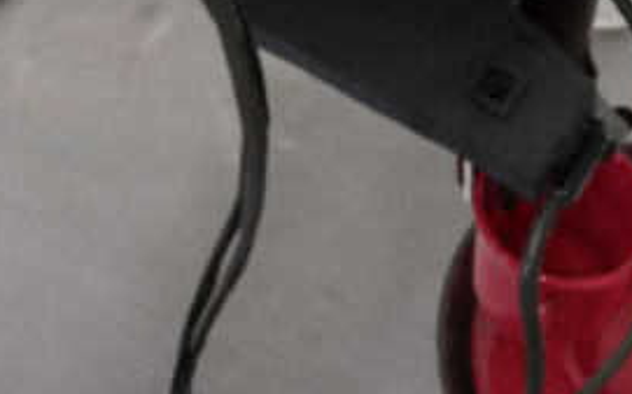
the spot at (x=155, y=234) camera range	61.9 cm
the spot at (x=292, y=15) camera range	27.6 cm
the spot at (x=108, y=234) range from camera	62.1 cm
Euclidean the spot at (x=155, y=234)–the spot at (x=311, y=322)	13.0 cm
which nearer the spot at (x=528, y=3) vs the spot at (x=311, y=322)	The spot at (x=528, y=3)
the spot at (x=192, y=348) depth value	27.0 cm
